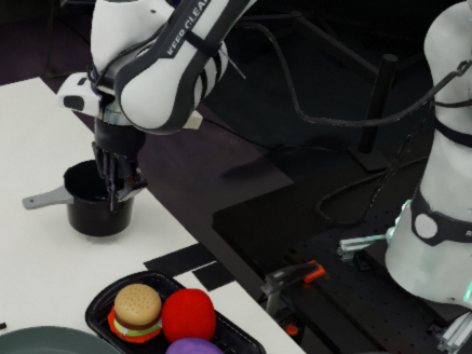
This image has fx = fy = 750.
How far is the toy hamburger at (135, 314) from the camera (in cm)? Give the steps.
Actual size ≈ 8.0 cm
Edges: (135, 284), (135, 342)
Size in the image = 342 - 284 = 58 px
Distance = focal length * actual size / size in the image = 750 * 8.0 / 58 = 103.4 cm
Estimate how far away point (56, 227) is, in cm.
123.2
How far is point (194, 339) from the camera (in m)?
0.982
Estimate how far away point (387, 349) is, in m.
1.035
